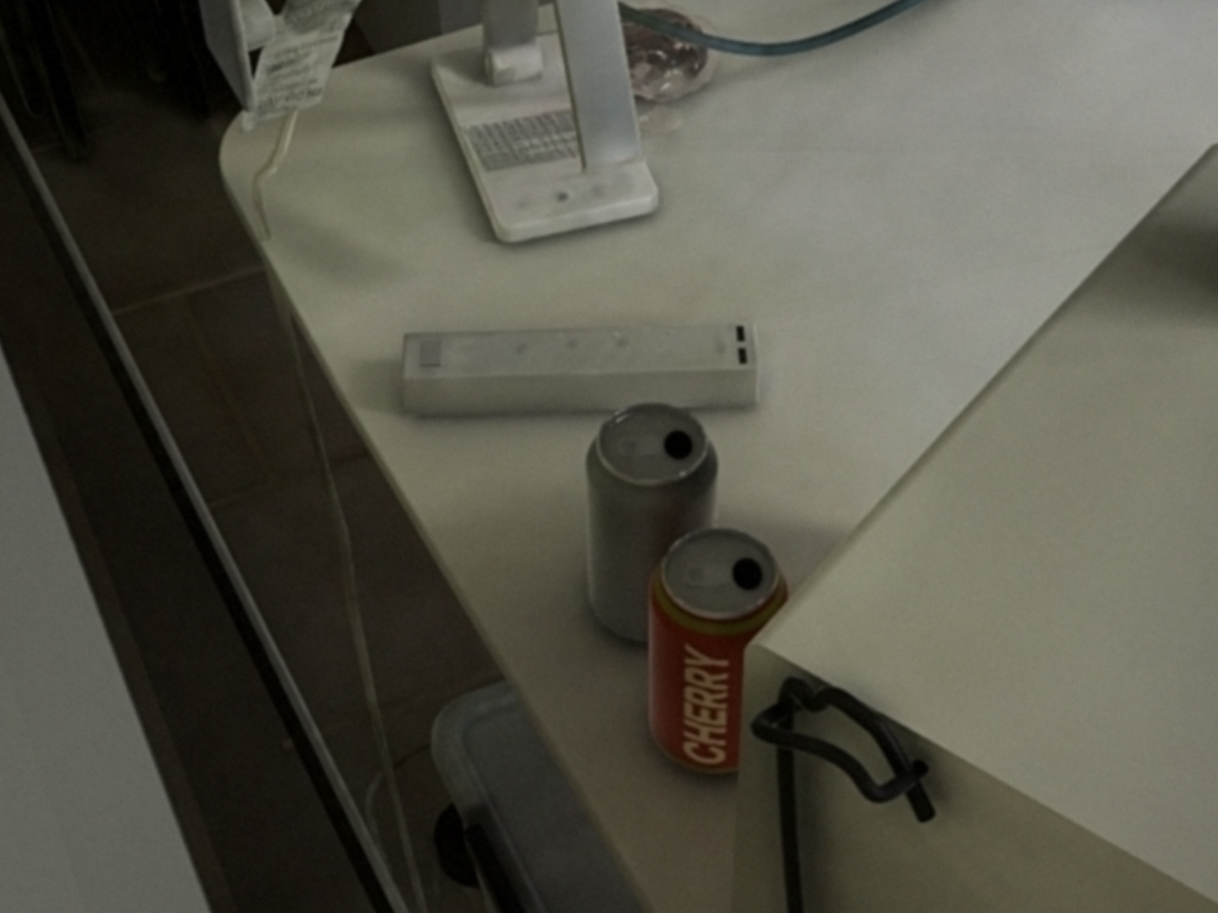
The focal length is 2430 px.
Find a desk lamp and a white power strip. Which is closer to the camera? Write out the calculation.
Desk lamp: at (528, 98), depth ~ 154.4 cm
White power strip: at (725, 360), depth ~ 135.6 cm
Depths: 135.6 < 154.4
Answer: white power strip
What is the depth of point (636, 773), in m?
1.211
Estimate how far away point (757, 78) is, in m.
1.572
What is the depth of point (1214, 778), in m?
0.817
